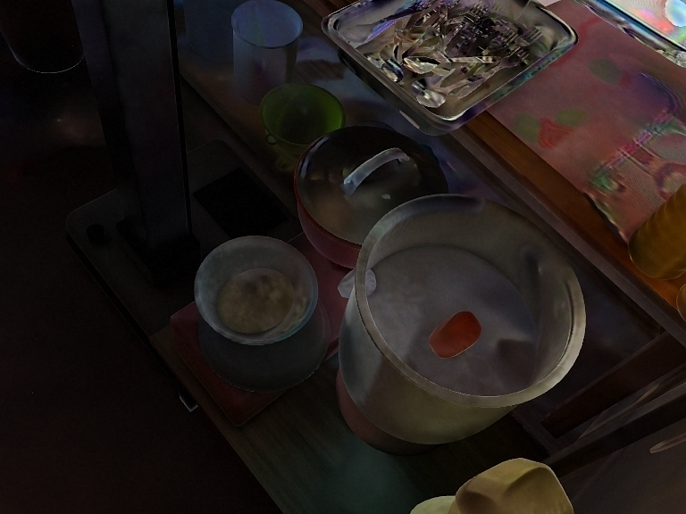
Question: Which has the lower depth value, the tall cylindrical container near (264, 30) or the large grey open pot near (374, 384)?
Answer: The large grey open pot.

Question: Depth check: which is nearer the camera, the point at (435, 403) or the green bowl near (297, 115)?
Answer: The point at (435, 403).

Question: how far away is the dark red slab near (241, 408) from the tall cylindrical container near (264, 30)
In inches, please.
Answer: 38.7 inches.

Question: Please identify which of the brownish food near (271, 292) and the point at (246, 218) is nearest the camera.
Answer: The brownish food near (271, 292).

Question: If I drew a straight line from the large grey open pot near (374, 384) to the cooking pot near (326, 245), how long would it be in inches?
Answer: 12.0 inches.

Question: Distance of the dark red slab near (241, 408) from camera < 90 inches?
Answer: Yes.

